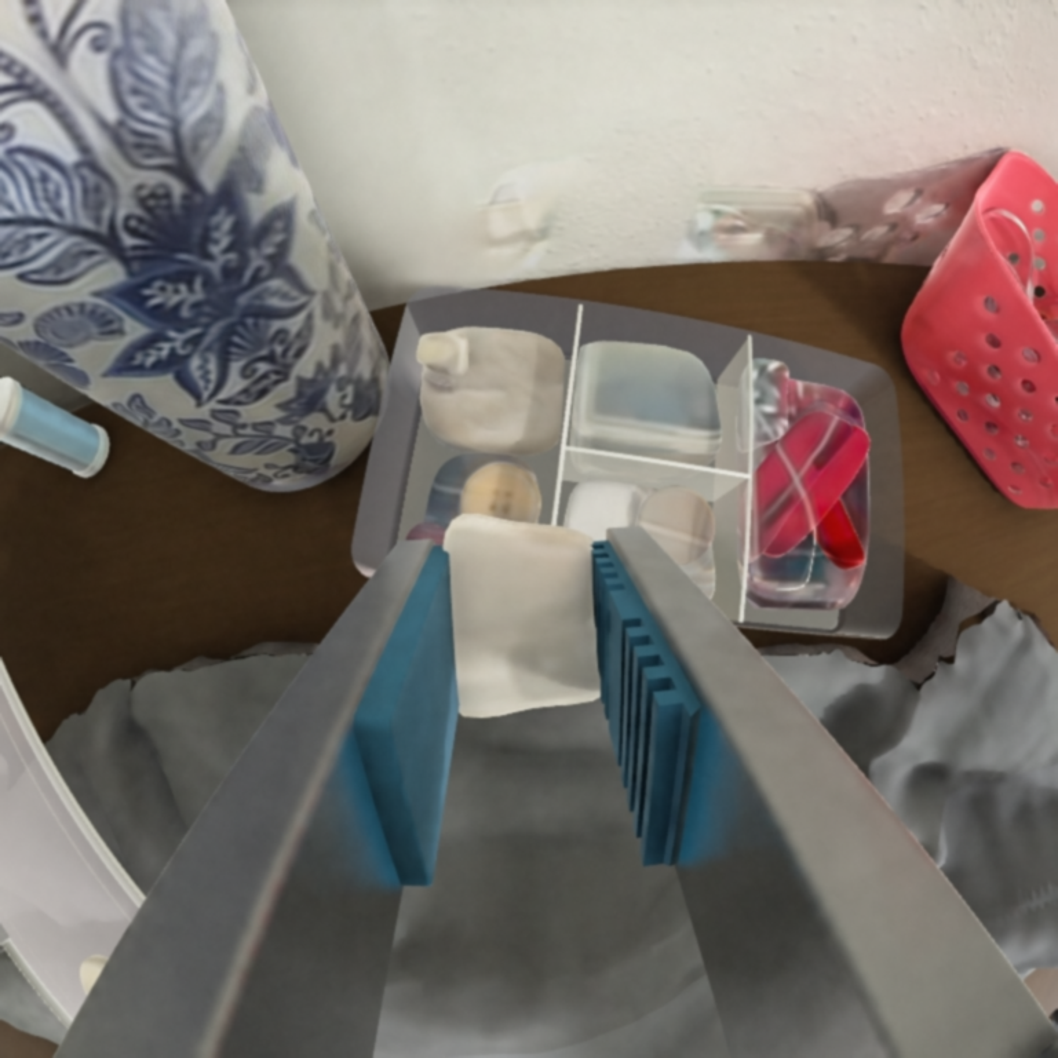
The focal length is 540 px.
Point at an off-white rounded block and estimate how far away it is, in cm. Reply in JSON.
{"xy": [471, 411], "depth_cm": 16.3}
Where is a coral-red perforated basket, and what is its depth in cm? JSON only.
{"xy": [933, 362], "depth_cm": 17.0}
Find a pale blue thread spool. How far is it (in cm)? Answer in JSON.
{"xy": [88, 449], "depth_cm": 16.9}
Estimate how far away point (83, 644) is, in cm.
16.7
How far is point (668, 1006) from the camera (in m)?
0.11
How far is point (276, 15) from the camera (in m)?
0.07
